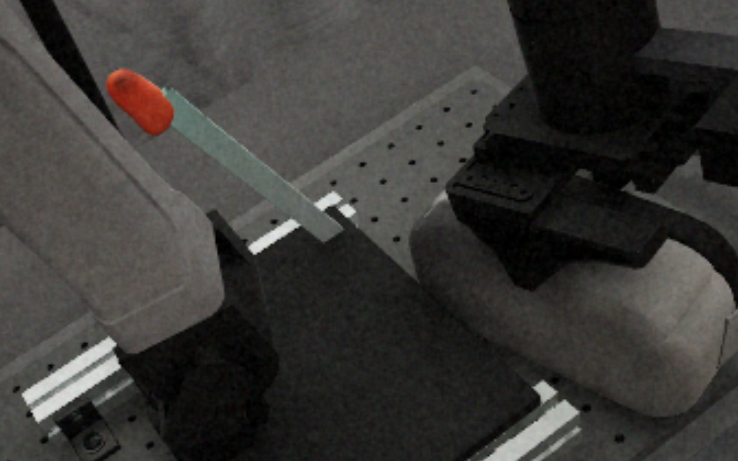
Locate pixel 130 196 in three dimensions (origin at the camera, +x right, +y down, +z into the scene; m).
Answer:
(-0.099, -0.014, 0.431)

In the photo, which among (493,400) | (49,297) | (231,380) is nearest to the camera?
(231,380)

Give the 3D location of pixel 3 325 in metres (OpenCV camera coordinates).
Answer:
(-0.257, 0.067, 0.729)

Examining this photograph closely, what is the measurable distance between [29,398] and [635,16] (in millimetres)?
416

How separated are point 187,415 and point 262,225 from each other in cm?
24.1

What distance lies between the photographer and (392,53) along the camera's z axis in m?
0.85

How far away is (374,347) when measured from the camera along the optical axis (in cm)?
58.3

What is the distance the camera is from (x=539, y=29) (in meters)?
0.42

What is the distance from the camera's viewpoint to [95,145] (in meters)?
0.42

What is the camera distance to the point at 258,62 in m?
2.32

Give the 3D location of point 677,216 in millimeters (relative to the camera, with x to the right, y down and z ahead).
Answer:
(155, -7, 535)

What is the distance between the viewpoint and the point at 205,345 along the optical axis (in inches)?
19.03

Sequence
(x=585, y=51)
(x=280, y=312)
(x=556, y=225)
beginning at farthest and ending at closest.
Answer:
(x=280, y=312) > (x=556, y=225) > (x=585, y=51)

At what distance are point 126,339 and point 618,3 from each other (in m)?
0.25

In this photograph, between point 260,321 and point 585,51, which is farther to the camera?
point 260,321

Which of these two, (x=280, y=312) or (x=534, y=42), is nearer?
(x=534, y=42)

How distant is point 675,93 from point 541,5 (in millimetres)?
78

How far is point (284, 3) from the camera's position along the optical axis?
2.26 m

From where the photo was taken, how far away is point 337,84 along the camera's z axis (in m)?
0.83

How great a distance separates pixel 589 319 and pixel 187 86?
1748 millimetres

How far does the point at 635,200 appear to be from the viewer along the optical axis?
0.55 m

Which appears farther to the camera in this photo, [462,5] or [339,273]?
[462,5]

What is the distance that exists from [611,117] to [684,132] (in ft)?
0.10
